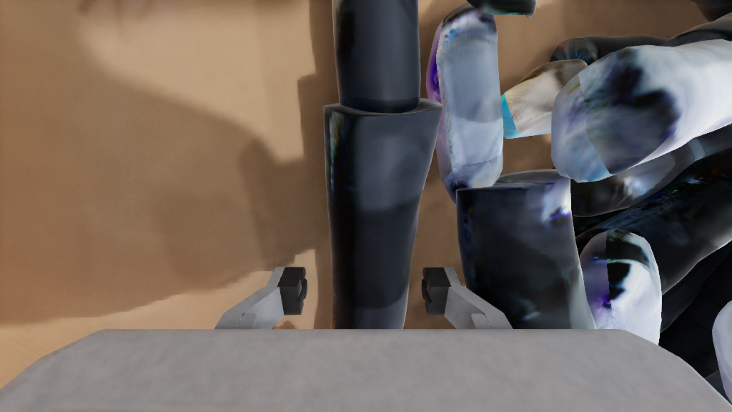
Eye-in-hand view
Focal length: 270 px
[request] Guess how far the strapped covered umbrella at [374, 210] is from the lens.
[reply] Its depth is about 10.8cm.
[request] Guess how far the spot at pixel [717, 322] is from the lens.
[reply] Its depth is about 11.5cm.
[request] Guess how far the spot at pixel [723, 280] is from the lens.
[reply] Its depth is about 19.2cm.
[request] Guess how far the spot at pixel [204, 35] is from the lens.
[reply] Its depth is about 10.3cm.
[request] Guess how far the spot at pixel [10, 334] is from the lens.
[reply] Its depth is about 11.7cm.
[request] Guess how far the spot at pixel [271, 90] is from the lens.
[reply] Its depth is about 12.0cm.
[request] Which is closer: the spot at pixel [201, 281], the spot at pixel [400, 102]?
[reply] The spot at pixel [400, 102] is closer to the camera.
